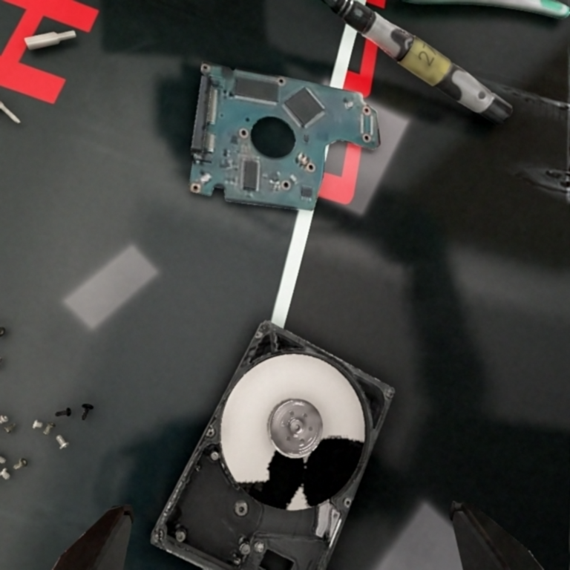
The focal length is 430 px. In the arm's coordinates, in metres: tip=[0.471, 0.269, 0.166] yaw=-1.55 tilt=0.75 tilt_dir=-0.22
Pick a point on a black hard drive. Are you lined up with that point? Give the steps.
Black hard drive: pixel (224, 527)
Going straight down, the gripper lands at: (254, 462)
Gap right in the picture ≈ -0.012 m
Gap up in the picture ≈ -0.025 m
Picture right, in the arm's axes = (cos(yaw), sin(yaw)) = (cos(-1.55), sin(-1.55)) = (0.021, -1.000)
Picture up, in the arm's axes = (-sin(yaw), cos(yaw)) = (1.000, 0.021)
Move = gap right × picture right + gap up × picture up = -0.012 × (0.021, -1.000) + (-0.025) × (1.000, 0.021) = (-0.025, 0.011) m
New position = tip + move = (0.471, 0.269) + (-0.025, 0.011) = (0.446, 0.280) m
Distance to move = √((-0.025)² + 0.011²) = 0.027 m
Lined up (within 0.02 m)? 0.027 ≥ 0.02, so no
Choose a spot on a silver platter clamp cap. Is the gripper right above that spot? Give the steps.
Silver platter clamp cap: pixel (300, 423)
Going straight down, the gripper lands at: (254, 462)
Gap right in the picture ≈ 0.019 m
Gap up in the picture ≈ 0.016 m
Picture right, in the arm's axes = (cos(yaw), sin(yaw)) = (cos(-1.55), sin(-1.55)) = (0.021, -1.000)
Picture up, in the arm's axes = (-sin(yaw), cos(yaw)) = (1.000, 0.021)
Move = gap right × picture right + gap up × picture up = 0.019 × (0.021, -1.000) + 0.016 × (1.000, 0.021) = (0.016, -0.019) m
New position = tip + move = (0.471, 0.269) + (0.016, -0.019) = (0.487, 0.250) m
Distance to move = √(0.016² + (-0.019)²) = 0.025 m
Lined up (within 0.02 m)? 0.025 ≥ 0.02, so no
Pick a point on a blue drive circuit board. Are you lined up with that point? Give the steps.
Blue drive circuit board: pixel (266, 176)
Going straight down, the gripper lands at: (254, 462)
Gap right in the picture ≈ 0.004 m
Gap up in the picture ≈ 0.134 m
Picture right, in the arm's axes = (cos(yaw), sin(yaw)) = (cos(-1.55), sin(-1.55)) = (0.021, -1.000)
Picture up, in the arm's axes = (-sin(yaw), cos(yaw)) = (1.000, 0.021)
Move = gap right × picture right + gap up × picture up = 0.004 × (0.021, -1.000) + 0.134 × (1.000, 0.021) = (0.134, -0.001) m
New position = tip + move = (0.471, 0.269) + (0.134, -0.001) = (0.605, 0.268) m
Distance to move = √(0.134² + (-0.001)²) = 0.134 m
Lined up (within 0.02 m)? 0.134 ≥ 0.02, so no
